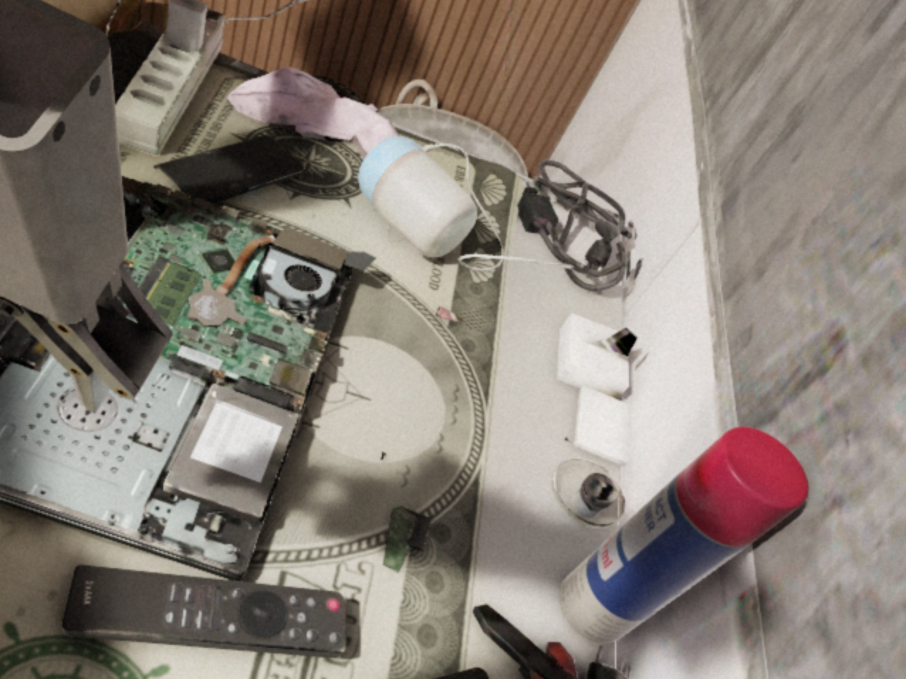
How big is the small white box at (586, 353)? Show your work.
Real span ≈ 6.9 cm
Edges: (558, 346), (628, 365)
Apparent span = √((628 - 558)² + (365 - 346)²) = 73 px
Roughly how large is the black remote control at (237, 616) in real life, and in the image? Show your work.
Real span ≈ 17.4 cm
Edges: (66, 599), (346, 628)
Apparent span = √((346 - 66)² + (628 - 599)²) = 281 px
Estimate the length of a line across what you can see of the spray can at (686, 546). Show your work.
Real span ≈ 5.8 cm
Edges: (650, 498), (708, 574)
Apparent span = √((708 - 650)² + (574 - 498)²) = 96 px
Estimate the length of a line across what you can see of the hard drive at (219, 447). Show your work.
Real span ≈ 7.0 cm
Edges: (187, 436), (278, 469)
Apparent span = √((278 - 187)² + (469 - 436)²) = 97 px
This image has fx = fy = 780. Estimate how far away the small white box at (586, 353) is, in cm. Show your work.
Distance from the camera = focal length · real span / apparent span = 780 · 6.9 / 73 = 73.7 cm
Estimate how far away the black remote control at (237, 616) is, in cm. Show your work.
Distance from the camera = focal length · real span / apparent span = 780 · 17.4 / 281 = 48.3 cm
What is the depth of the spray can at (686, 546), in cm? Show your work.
Distance from the camera = focal length · real span / apparent span = 780 · 5.8 / 96 = 47.1 cm
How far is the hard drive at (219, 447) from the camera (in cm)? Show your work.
Distance from the camera = focal length · real span / apparent span = 780 · 7.0 / 97 = 56.3 cm
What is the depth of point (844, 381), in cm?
45.9
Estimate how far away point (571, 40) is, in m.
1.51
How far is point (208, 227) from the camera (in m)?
0.70
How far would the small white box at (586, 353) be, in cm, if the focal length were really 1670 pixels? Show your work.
Distance from the camera = focal length · real span / apparent span = 1670 · 6.9 / 73 = 157.8 cm
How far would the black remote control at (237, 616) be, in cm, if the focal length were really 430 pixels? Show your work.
Distance from the camera = focal length · real span / apparent span = 430 · 17.4 / 281 = 26.6 cm
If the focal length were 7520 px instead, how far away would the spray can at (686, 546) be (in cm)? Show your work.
Distance from the camera = focal length · real span / apparent span = 7520 · 5.8 / 96 = 454.3 cm
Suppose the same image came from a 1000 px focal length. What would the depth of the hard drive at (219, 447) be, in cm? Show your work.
Distance from the camera = focal length · real span / apparent span = 1000 · 7.0 / 97 = 72.2 cm
